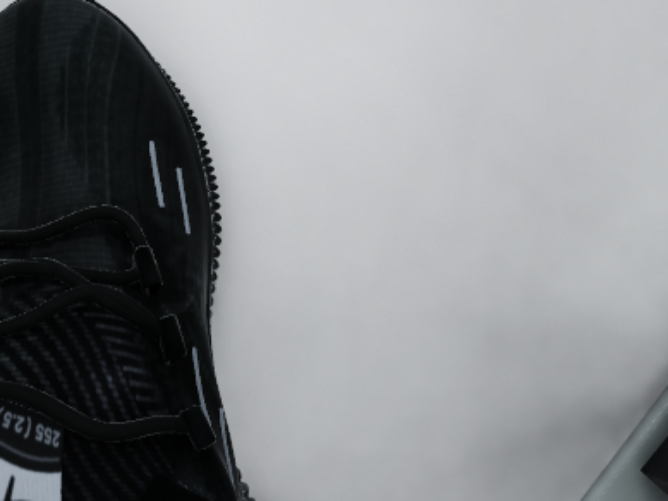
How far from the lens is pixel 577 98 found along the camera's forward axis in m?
0.233

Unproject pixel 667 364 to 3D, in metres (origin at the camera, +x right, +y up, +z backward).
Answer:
(0.128, -0.045, -0.224)

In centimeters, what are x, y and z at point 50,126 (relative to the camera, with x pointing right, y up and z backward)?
(-9.1, 4.0, -15.4)

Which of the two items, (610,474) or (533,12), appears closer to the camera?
(610,474)

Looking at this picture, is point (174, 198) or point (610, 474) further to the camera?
point (610, 474)

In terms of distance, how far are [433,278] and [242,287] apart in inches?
3.03

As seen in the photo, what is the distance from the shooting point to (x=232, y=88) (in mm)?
213

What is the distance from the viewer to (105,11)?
0.595ft

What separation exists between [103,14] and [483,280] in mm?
177

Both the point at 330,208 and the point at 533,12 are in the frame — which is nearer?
the point at 330,208

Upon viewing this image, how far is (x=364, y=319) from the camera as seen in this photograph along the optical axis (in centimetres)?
21.0

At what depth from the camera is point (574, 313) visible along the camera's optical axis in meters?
0.222

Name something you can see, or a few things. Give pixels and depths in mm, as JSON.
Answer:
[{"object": "black shoe", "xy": [112, 241], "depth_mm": 137}]

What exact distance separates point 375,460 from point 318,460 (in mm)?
22

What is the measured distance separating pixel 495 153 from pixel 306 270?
93mm

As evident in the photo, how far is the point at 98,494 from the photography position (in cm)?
10.1

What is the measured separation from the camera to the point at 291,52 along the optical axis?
21.9 cm

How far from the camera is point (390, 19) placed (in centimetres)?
22.6
